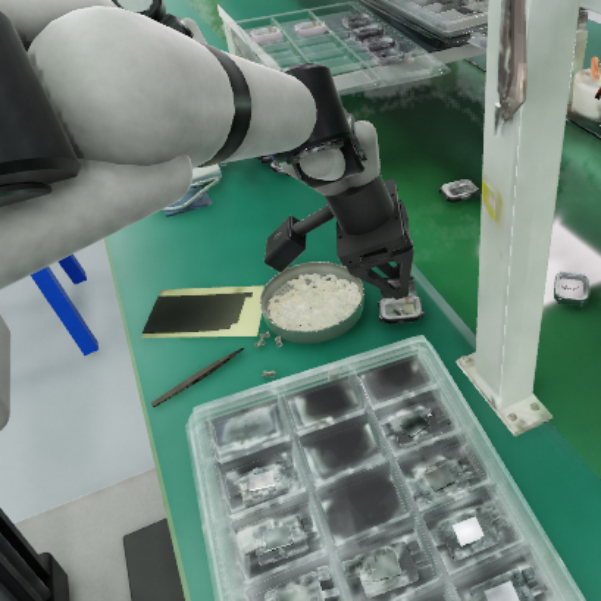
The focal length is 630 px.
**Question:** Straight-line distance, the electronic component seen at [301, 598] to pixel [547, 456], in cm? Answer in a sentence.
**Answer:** It's about 23.9 centimeters.

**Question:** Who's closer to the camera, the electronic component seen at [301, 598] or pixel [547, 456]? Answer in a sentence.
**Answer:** Pretty sure it's the electronic component seen at [301, 598].

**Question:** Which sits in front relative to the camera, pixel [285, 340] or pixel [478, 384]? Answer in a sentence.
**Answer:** The closer one is pixel [478, 384].

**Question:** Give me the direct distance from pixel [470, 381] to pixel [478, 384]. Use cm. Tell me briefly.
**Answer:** About 1.1 centimeters.

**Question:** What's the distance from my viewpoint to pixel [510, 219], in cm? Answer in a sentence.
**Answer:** It's roughly 43.2 centimeters from the lens.

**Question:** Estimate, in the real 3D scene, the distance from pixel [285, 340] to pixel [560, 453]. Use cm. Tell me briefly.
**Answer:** 29.9 centimeters

